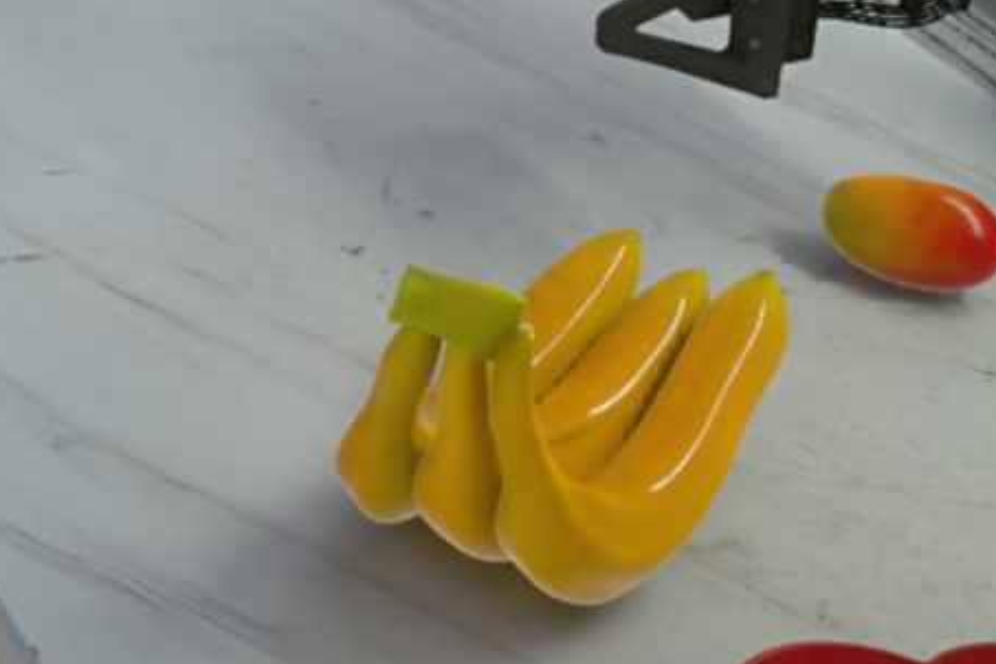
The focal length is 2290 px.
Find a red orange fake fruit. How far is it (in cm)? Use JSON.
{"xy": [970, 238], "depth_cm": 99.2}
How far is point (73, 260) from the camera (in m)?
0.840
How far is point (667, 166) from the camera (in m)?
1.060
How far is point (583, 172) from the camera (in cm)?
102.9
